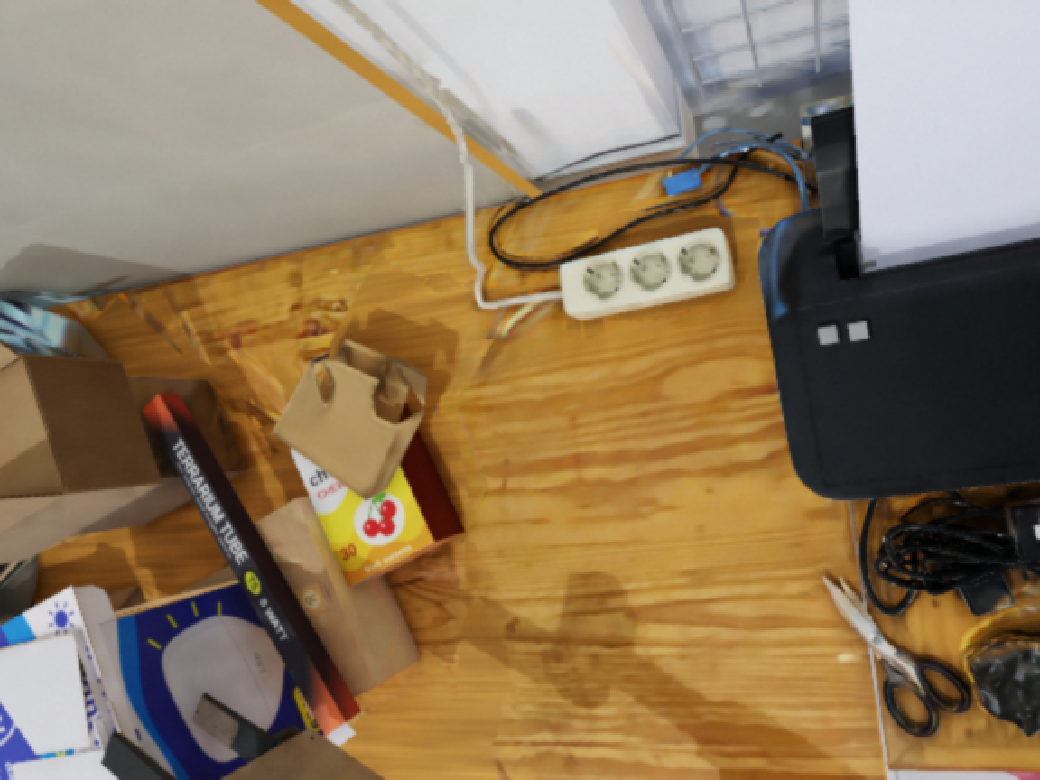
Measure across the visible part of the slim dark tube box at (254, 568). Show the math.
Actual span ≈ 39.5 cm
Edges: (155, 395), (350, 736)
Span in the image = √((350 - 155)² + (736 - 395)²) = 393 px
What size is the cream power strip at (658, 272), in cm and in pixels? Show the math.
Actual span ≈ 16.0 cm
Edges: (561, 294), (731, 256)
Span in the image = √((731 - 561)² + (294 - 256)²) = 174 px
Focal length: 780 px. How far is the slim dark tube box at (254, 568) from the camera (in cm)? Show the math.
Distance from the camera = focal length · actual span / span in the image = 780 · 39.5 / 393 = 78.4 cm
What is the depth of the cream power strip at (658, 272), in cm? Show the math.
Distance from the camera = focal length · actual span / span in the image = 780 · 16.0 / 174 = 71.7 cm
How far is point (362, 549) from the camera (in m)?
0.772
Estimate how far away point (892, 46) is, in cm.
41.9
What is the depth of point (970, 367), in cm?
54.5
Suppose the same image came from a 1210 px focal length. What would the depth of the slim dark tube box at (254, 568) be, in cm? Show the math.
Distance from the camera = focal length · actual span / span in the image = 1210 · 39.5 / 393 = 121.6 cm
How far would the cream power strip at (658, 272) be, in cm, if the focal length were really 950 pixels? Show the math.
Distance from the camera = focal length · actual span / span in the image = 950 · 16.0 / 174 = 87.4 cm
